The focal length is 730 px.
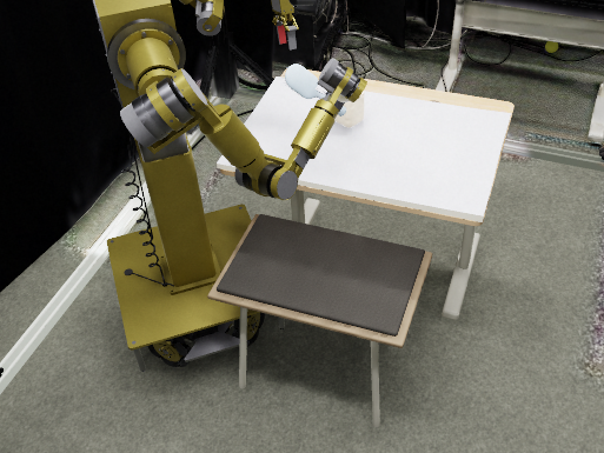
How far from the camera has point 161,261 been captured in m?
2.44

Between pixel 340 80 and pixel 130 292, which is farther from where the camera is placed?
pixel 130 292

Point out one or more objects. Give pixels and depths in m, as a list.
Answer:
- small dark-topped furniture (331, 281): 2.126 m

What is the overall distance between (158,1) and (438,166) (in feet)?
3.05

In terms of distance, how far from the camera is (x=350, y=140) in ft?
7.34

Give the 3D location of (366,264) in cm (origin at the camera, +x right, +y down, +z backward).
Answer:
(19.3, 11.2, -216.9)

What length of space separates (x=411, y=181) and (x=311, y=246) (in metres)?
0.37

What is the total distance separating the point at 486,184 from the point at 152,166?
0.94 meters

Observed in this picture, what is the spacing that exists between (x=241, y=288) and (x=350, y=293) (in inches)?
12.42

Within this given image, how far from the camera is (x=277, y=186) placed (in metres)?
1.68

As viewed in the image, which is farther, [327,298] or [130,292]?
[130,292]

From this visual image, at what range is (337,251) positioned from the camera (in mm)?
2214

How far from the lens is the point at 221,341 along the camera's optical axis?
237.1cm

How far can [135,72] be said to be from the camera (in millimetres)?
1557

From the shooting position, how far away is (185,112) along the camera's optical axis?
1481 millimetres

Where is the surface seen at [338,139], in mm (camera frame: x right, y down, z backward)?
(113, -268, -2243)

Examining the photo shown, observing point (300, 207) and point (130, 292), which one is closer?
point (130, 292)

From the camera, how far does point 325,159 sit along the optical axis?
2.18m
